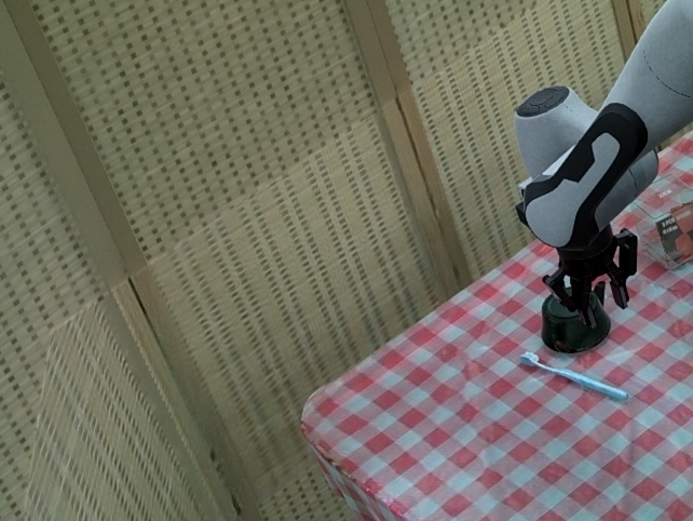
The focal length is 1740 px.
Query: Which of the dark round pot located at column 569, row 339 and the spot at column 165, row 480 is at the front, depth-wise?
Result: the dark round pot located at column 569, row 339
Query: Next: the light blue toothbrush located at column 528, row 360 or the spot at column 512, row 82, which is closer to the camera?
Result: the light blue toothbrush located at column 528, row 360
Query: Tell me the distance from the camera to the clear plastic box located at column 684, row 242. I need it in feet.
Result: 8.3 ft
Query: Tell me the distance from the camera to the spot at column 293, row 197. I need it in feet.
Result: 9.0 ft
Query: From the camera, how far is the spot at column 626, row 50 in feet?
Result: 9.9 ft
